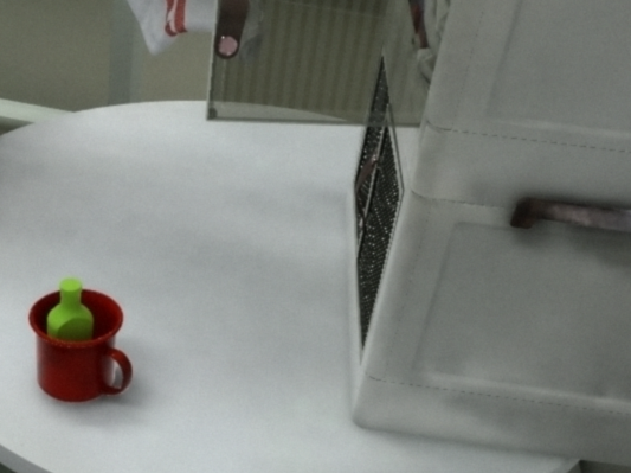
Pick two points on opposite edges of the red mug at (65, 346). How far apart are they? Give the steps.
True span ≈ 8.0 cm
Endpoints: (35, 351), (115, 340)
Span in pixels = √((115 - 35)² + (351 - 340)²) = 81 px
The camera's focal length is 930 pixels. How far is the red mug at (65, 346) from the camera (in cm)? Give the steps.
Distance from the camera = focal length × true span / span in pixels = 930 × 8.0 / 81 = 91.9 cm
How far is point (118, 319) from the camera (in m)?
0.912
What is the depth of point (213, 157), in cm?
139.7
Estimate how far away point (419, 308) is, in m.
0.848
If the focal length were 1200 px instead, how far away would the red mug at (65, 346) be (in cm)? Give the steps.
Distance from the camera = focal length × true span / span in pixels = 1200 × 8.0 / 81 = 118.5 cm
